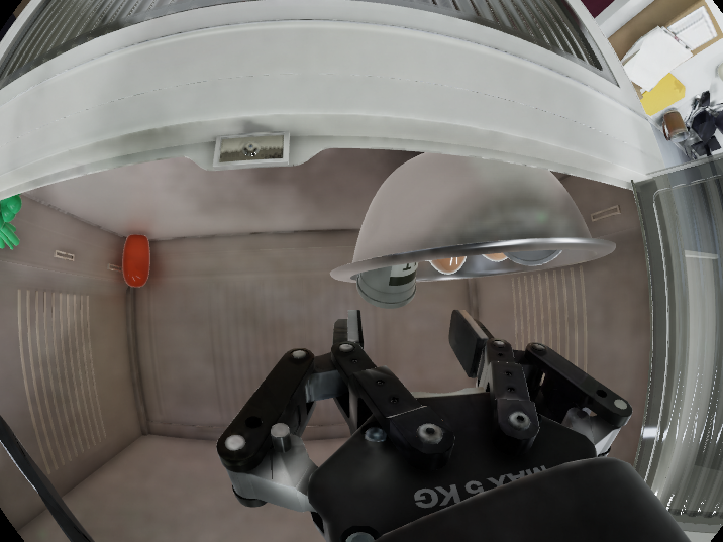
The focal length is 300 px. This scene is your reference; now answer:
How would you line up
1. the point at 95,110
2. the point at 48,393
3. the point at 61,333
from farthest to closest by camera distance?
the point at 61,333 → the point at 48,393 → the point at 95,110

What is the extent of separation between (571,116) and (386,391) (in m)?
0.129

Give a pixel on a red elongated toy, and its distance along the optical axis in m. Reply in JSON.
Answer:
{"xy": [136, 264], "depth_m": 0.280}

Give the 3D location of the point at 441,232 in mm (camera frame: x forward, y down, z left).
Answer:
(127, -17, -35)

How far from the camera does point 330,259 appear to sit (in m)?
0.360

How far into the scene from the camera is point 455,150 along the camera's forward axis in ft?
0.309

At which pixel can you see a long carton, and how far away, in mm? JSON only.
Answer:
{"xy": [620, 42], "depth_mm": 396}

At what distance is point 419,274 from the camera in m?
0.274

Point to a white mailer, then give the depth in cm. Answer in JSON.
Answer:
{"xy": [642, 72], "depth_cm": 41.6}

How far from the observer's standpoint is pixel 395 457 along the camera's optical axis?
66 mm

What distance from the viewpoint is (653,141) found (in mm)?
110

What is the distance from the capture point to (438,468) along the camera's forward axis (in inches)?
2.36

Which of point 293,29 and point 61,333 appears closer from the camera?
point 293,29

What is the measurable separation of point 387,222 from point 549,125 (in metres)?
0.090

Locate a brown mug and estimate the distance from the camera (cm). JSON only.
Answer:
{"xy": [678, 125], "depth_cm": 58.8}

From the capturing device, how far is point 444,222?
0.127 metres

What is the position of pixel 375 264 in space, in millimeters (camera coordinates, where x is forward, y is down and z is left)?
(134, -3, -6)

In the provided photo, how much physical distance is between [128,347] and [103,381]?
0.069 m

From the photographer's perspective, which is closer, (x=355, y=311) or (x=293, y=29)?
(x=293, y=29)

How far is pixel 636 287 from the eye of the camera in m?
0.147

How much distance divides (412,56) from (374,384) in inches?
4.24
